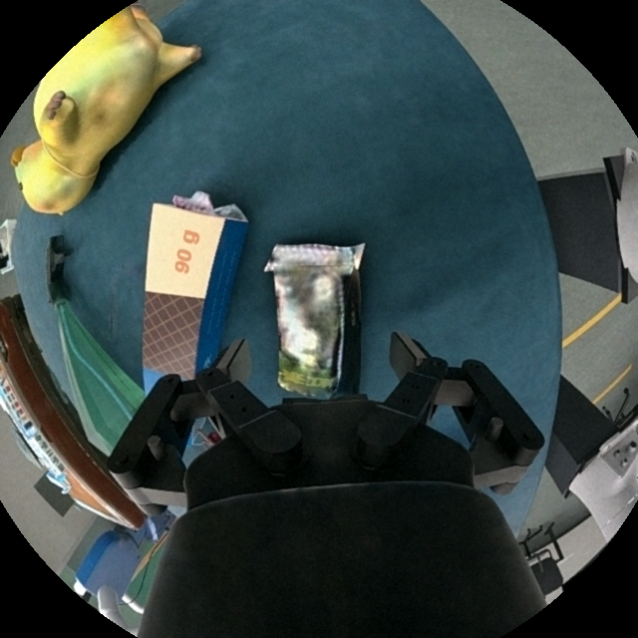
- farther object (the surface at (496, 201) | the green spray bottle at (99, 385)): The green spray bottle at (99, 385).
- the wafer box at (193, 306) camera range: 146 mm.
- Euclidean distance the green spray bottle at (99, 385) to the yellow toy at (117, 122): 237 mm.
